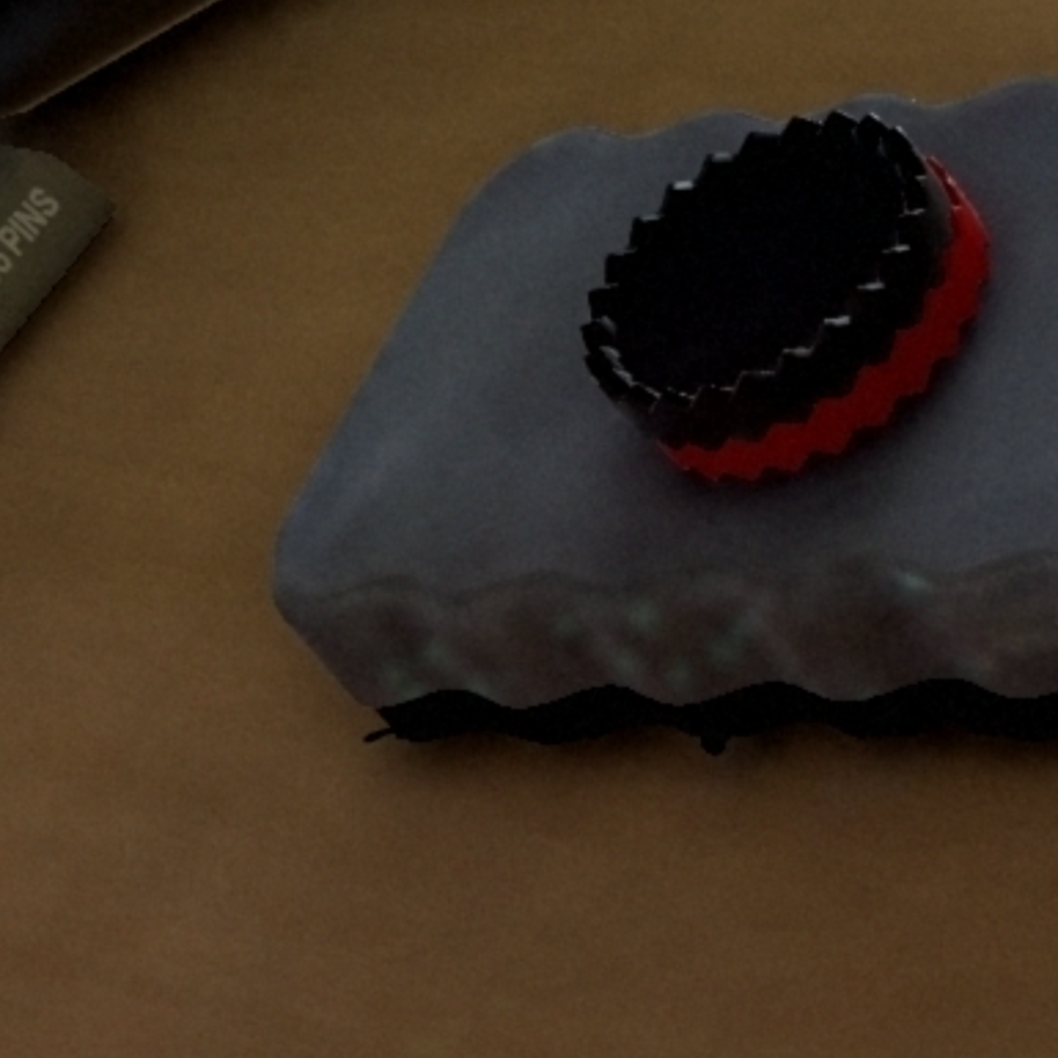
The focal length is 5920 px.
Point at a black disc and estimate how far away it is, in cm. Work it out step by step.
Location: (779, 320)
Edges: (613, 406), (922, 158)
Size in the image = sqrt((922 - 613)^2 + (406 - 158)^2) = 396 px
Actual size ≈ 3.2 cm
Distance = focal length * actual size / size in the image = 5920 * 3.2 / 396 = 47.8 cm
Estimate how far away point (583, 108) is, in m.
0.57
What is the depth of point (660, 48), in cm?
57.0
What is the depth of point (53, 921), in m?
0.53
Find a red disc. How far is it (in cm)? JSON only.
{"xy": [908, 372], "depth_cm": 47.3}
